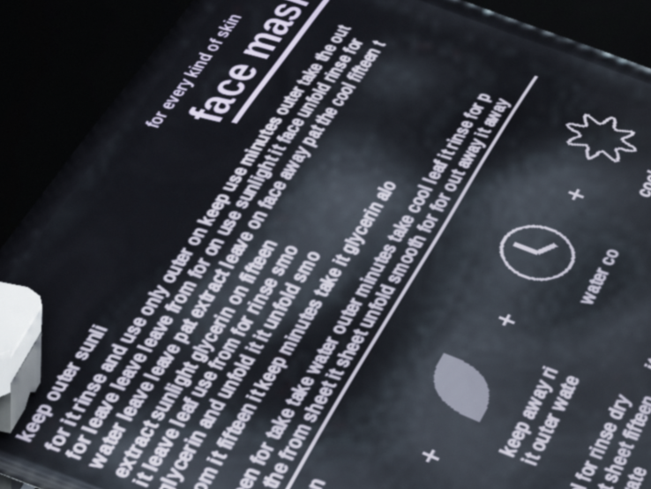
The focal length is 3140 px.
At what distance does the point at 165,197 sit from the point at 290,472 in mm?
63

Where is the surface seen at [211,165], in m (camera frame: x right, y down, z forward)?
(-0.019, -0.013, 0.520)

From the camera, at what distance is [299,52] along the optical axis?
544 mm

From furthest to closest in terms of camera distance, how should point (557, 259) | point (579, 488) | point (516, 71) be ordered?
point (516, 71) > point (557, 259) > point (579, 488)

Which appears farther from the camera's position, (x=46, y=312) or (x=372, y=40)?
(x=372, y=40)

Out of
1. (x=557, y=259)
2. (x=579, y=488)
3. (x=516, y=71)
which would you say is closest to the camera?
(x=579, y=488)

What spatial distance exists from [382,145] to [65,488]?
0.094m

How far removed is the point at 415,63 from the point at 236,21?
0.107 ft

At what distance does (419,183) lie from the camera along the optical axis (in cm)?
52.1

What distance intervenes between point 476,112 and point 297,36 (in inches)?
1.40

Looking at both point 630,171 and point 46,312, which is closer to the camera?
point 46,312

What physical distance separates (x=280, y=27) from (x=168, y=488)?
0.112m

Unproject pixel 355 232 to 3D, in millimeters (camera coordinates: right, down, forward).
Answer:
(5, -2, 511)

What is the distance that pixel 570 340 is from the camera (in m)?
0.496

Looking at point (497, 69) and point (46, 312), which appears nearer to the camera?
point (46, 312)

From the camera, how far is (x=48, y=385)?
481 mm

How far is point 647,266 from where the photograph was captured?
0.510 metres

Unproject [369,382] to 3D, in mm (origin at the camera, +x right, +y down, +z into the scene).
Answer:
(7, 21, 486)

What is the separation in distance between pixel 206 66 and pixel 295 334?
0.221 feet

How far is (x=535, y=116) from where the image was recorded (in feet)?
1.760

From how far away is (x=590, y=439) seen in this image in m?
0.482

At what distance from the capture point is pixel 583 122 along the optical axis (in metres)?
0.536

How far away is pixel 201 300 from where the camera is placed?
19.56 inches
